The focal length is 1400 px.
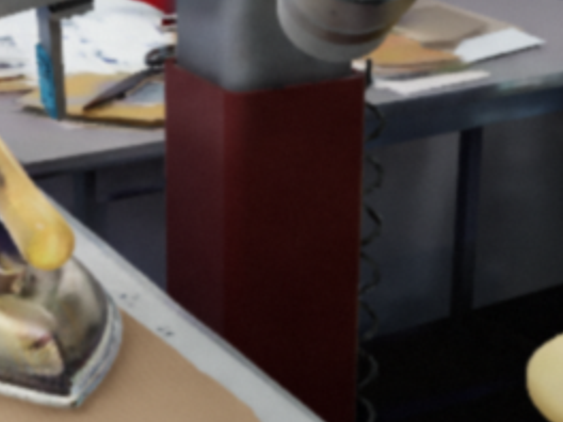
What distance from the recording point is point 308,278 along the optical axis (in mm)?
1230

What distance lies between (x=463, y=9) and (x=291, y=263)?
1148mm

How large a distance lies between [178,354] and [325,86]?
38.4cm

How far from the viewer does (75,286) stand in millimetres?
863

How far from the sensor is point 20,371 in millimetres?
797

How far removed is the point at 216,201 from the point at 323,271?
0.12 m

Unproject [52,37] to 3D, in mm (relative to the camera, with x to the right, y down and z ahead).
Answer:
(-135, -102, 810)

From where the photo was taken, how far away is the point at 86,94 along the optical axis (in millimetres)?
1727

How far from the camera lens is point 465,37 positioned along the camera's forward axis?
2.08 metres

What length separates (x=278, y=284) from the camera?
1.22 m

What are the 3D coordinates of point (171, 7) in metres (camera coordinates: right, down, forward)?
(-0.168, -0.312, 2.123)

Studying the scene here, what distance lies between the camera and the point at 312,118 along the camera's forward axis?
1.18 m

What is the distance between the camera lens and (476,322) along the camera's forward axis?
262.0 centimetres
